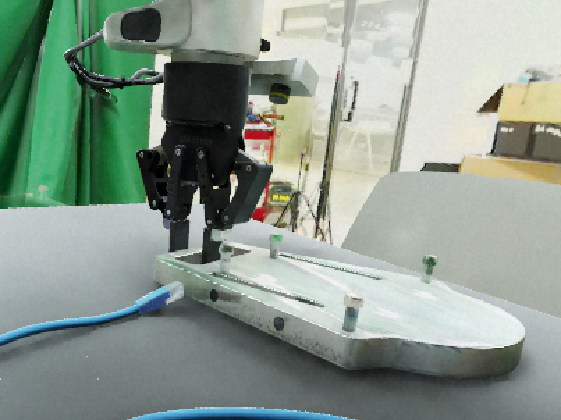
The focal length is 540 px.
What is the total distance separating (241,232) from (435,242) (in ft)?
1.233

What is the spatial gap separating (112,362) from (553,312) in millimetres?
678

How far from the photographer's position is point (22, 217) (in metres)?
0.659

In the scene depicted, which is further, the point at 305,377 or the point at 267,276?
the point at 267,276

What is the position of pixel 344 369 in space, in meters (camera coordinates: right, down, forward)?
(0.039, 0.100, 0.341)

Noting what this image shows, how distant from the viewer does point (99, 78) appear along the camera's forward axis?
1.690 ft

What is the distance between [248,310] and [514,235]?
61.1 cm

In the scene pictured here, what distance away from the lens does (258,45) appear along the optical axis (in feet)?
1.537

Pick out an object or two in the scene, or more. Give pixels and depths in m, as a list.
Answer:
- pale green slab (418,324): 0.372 m

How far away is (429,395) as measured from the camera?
0.322m

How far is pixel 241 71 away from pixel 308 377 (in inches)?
10.15

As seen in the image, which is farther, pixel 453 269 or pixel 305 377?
pixel 453 269

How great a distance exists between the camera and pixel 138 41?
431 millimetres

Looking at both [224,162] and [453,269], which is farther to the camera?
[453,269]

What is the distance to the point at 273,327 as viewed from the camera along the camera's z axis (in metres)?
0.371

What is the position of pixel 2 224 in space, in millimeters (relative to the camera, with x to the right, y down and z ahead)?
(-333, 16, 611)

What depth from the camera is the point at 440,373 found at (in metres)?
0.342

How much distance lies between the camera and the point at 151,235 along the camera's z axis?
2.091 feet
